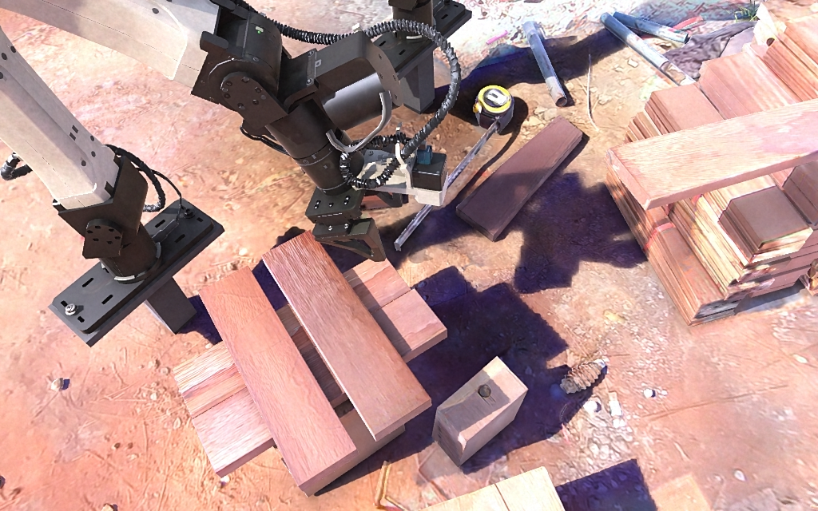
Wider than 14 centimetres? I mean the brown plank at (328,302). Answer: no
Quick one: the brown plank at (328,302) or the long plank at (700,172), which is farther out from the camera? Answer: the brown plank
